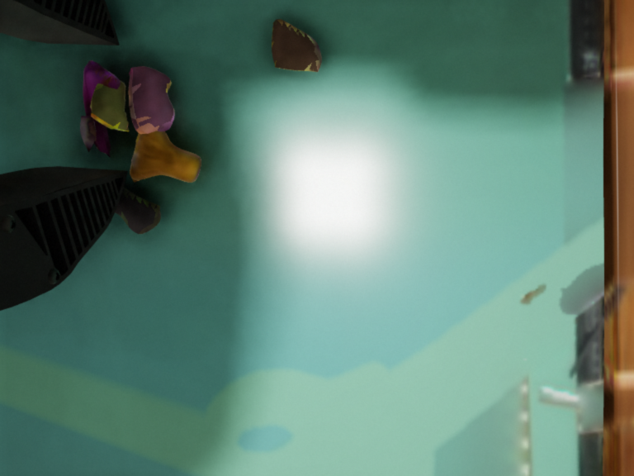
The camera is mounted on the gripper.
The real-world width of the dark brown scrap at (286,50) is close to 1.3 centimeters.
